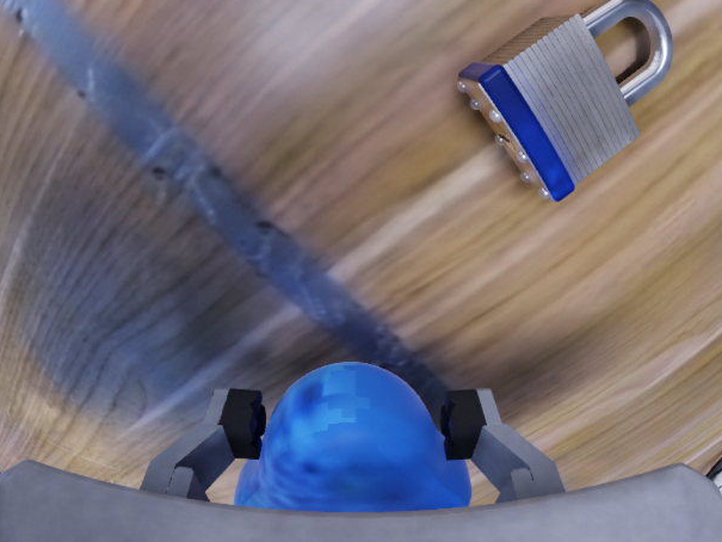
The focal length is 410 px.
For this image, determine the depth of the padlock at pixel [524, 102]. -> The z-distance from the camera to the padlock at pixel [524, 102] is 0.094 m.
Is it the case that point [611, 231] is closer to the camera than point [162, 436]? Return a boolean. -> True
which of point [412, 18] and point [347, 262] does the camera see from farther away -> For point [412, 18] versus point [347, 262], the deeper object is point [347, 262].
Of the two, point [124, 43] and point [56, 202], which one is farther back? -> Of point [124, 43] and point [56, 202], the more distant from the viewpoint is point [56, 202].
